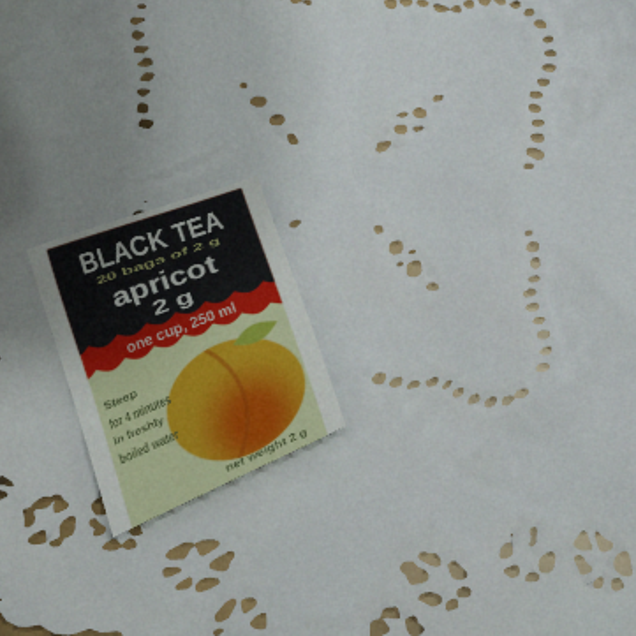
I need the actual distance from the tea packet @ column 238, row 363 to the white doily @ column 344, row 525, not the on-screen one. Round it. 4 cm
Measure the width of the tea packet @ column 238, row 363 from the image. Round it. 5 cm
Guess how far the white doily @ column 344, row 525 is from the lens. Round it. 47 cm
